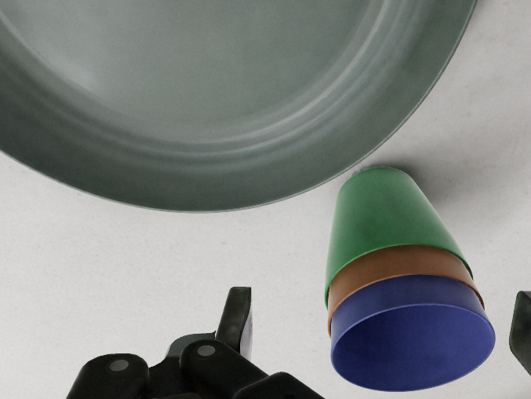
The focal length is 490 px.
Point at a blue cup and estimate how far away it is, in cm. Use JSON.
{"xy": [450, 330], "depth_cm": 26.2}
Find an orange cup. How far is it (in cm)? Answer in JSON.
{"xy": [341, 284], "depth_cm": 23.5}
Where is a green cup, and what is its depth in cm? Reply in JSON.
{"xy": [366, 205], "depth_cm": 26.0}
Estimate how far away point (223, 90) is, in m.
0.250
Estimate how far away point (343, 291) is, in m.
0.230
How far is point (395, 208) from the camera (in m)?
0.251
